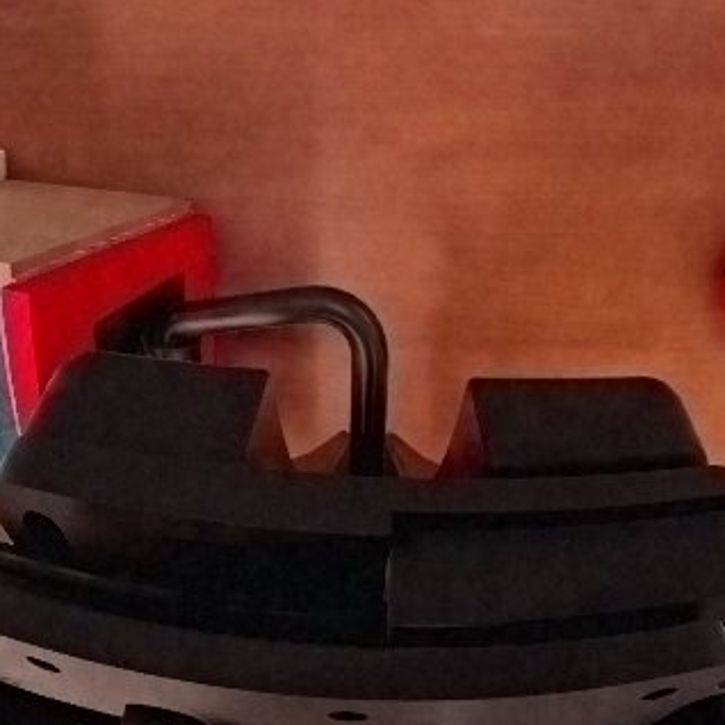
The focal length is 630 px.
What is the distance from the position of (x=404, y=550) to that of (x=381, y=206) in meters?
0.15

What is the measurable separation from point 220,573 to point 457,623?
0.072ft

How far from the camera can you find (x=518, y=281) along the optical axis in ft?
0.58

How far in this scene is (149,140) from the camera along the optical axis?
0.18m

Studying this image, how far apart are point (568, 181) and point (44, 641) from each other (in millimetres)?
165

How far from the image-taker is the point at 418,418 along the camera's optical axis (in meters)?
0.20

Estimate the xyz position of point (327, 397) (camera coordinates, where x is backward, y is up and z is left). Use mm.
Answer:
(-207, -12, 11)

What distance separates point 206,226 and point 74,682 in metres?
0.16

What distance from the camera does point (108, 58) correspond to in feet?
0.58

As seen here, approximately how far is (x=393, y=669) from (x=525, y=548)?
1.3 cm

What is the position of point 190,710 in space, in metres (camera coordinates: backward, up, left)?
(-0.039, -0.025, 0.012)

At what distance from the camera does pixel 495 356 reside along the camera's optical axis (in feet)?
0.62

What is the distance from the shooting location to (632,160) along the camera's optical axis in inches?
6.17

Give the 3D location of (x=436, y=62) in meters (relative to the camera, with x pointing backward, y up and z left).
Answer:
(-0.157, 0.082, -0.020)

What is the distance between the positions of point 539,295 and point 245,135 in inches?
3.92

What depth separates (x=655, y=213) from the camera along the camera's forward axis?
6.35 inches

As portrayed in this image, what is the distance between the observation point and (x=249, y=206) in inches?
7.33

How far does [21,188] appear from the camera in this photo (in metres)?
0.19
